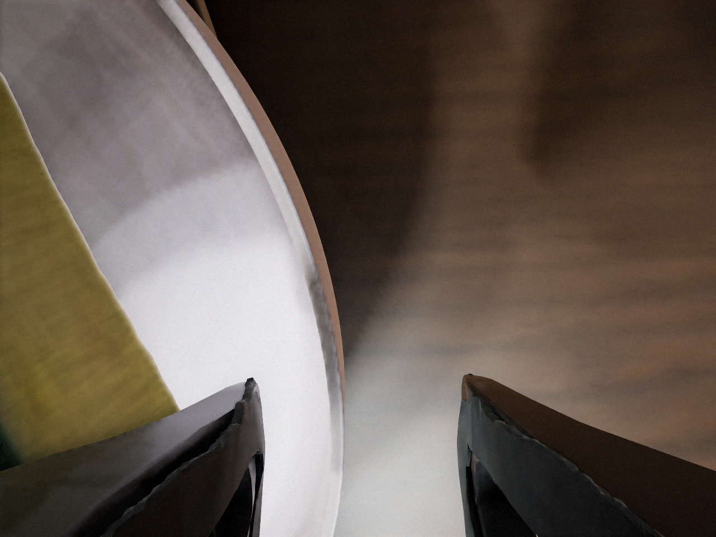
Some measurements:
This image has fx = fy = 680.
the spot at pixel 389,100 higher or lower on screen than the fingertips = higher
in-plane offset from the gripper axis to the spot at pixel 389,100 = right 0.6 cm, up 4.3 cm
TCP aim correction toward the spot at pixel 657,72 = right 5.4 cm, up 4.9 cm
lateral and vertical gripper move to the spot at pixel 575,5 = right 3.9 cm, up 6.0 cm
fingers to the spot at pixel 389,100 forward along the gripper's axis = 4.7 cm
